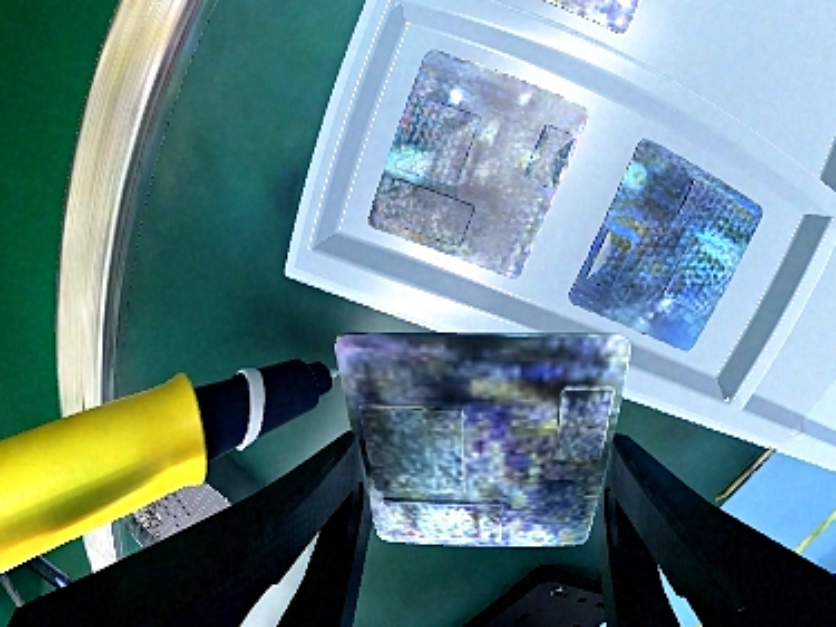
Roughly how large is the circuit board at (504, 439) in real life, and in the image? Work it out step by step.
Physical size ≈ 5.5 cm
Opposite edges: (358, 439), (610, 439)
Size in pixels = 610 - 358 = 252 px
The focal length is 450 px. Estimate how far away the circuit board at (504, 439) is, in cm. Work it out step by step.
Distance = focal length · physical size / size in pixels = 450 · 5.5 / 252 = 9.8 cm
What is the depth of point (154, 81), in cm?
13.2
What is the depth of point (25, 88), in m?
0.135
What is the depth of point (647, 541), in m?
0.065
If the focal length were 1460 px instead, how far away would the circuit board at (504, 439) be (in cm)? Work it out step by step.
Distance = focal length · physical size / size in pixels = 1460 · 5.5 / 252 = 31.9 cm
